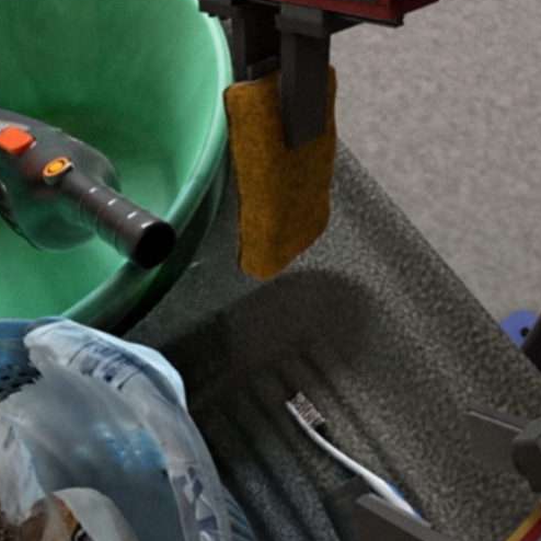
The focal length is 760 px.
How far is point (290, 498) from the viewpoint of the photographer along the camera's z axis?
0.595 metres

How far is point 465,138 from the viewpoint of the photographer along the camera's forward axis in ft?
5.525

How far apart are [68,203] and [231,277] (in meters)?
0.138

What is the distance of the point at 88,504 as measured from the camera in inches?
19.19

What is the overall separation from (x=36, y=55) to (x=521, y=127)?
1214 millimetres

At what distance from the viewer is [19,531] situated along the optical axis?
508mm

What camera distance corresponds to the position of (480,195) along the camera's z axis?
5.304 ft

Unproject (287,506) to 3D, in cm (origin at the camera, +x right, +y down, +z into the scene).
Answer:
(1.4, 17.2, 59.5)

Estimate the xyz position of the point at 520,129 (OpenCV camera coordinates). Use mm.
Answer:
(576, -324, 1689)

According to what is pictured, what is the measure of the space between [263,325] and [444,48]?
1395 mm

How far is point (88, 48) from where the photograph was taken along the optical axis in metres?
0.804

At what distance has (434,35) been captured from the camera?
182.6 centimetres

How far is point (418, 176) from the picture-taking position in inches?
64.70

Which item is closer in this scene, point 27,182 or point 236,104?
point 236,104

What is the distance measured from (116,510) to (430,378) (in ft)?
0.779
